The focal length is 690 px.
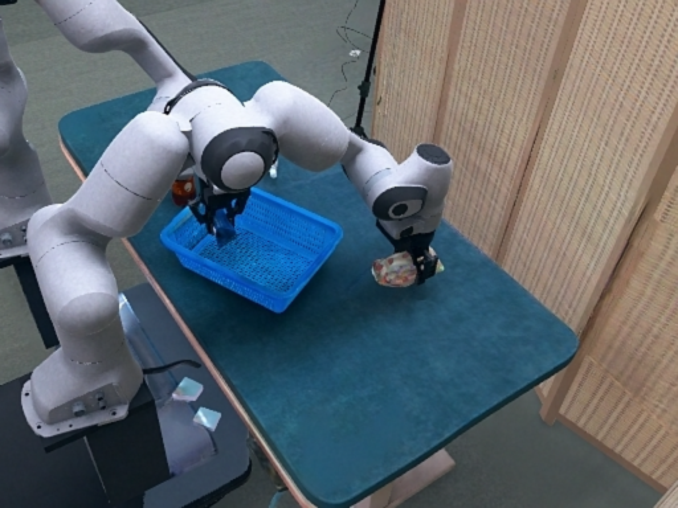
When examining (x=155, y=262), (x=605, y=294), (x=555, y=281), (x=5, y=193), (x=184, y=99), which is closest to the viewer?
(x=184, y=99)

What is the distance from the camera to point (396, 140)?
2.921 metres

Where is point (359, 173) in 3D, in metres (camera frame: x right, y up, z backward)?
(0.040, 0.156, -1.348)

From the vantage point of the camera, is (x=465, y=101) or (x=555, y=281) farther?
(x=465, y=101)

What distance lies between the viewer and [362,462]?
130.2 centimetres

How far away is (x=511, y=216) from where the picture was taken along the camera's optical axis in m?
2.287

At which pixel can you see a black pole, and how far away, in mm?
(374, 44), 2485 mm

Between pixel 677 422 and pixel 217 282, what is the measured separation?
1308mm

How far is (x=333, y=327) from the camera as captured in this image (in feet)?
4.985

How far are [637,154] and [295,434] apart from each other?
1.015m

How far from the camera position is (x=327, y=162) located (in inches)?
45.42

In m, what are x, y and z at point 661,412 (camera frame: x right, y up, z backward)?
(0.892, -0.438, -1.919)

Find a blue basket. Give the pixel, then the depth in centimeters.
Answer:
(191, 259), 149.4 centimeters

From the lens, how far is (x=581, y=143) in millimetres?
1836

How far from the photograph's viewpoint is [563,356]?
151.1cm

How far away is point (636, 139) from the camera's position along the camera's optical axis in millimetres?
1618

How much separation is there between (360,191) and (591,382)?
1108 millimetres

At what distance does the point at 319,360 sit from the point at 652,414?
1067 millimetres

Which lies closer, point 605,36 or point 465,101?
point 605,36
